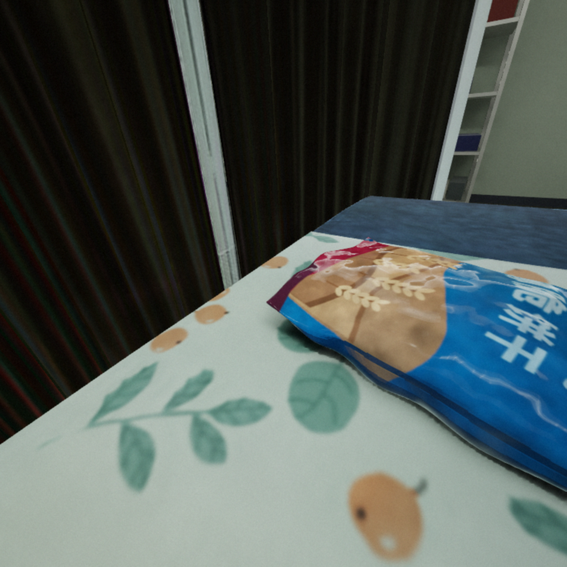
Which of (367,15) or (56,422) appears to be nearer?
(56,422)

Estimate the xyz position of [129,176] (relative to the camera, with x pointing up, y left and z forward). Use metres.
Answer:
(0.171, 0.245, 0.419)

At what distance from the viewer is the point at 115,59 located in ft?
1.17

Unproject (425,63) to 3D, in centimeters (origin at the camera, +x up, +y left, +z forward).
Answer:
(39.4, -25.5, 47.2)

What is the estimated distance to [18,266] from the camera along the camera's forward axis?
387 mm

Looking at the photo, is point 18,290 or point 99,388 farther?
point 18,290

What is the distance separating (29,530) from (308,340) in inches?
4.73

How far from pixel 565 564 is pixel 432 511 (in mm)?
32

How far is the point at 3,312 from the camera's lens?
0.40m

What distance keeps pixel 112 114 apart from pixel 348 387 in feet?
1.57

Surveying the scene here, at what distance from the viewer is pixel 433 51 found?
465mm

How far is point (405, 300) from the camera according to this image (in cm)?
11.7

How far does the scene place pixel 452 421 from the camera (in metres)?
0.09

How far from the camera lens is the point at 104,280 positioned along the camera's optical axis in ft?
1.50

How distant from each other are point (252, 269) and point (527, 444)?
0.56 meters

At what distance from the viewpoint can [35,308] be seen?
16.45 inches

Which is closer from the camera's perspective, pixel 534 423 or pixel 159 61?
pixel 534 423
